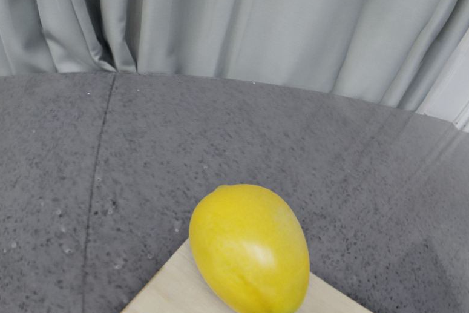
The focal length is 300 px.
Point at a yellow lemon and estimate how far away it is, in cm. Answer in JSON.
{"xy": [267, 273], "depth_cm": 13.6}
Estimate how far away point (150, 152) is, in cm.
26.6
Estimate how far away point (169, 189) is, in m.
0.245
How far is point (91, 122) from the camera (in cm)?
27.2
